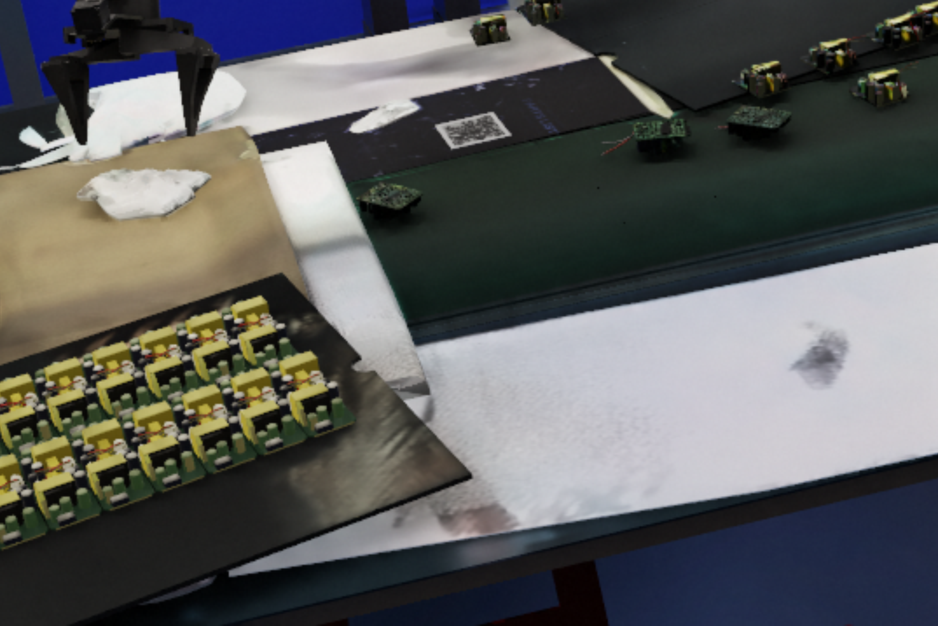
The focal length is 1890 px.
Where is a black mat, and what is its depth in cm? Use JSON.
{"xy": [531, 109], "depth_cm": 176.3}
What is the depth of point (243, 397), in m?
1.306
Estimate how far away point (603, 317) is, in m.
1.417
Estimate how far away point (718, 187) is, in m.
1.582
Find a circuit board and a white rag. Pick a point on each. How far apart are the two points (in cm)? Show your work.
Circuit board: pixel (531, 7), depth ≈ 182.1 cm
White rag: pixel (147, 194), depth ≈ 166.2 cm
Offset in the image plane ≈ 39.9 cm
Depth offset = 182.1 - 166.2 = 15.9 cm
Distance = √(offset in the image plane² + depth offset²) = √(39.9² + 15.9²) = 43.0 cm
